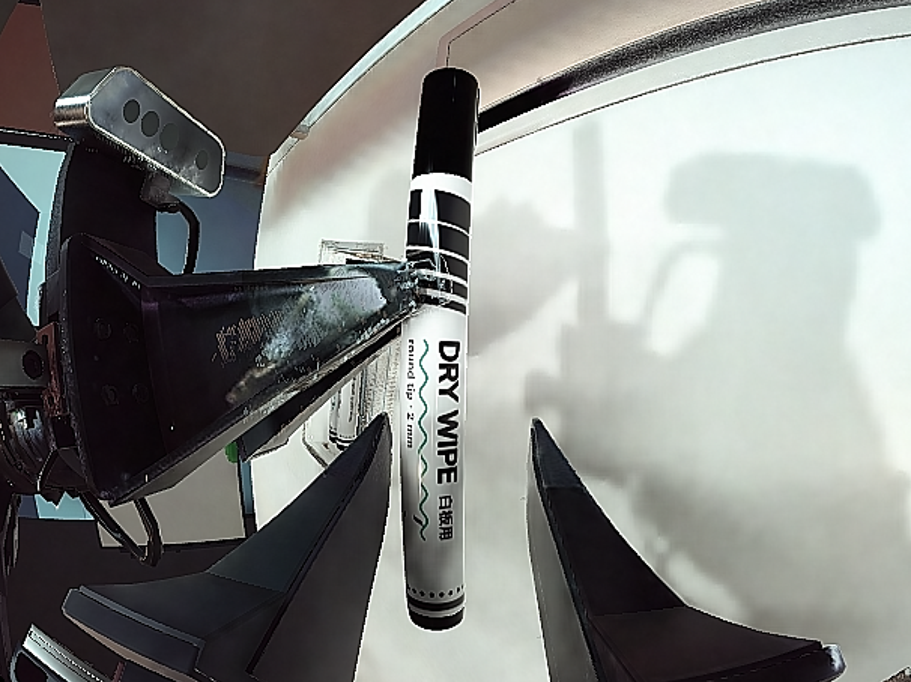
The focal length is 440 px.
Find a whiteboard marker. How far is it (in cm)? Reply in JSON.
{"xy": [427, 561], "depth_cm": 8.7}
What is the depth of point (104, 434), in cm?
6.1
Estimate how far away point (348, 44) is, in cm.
31.5
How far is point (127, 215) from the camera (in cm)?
11.3
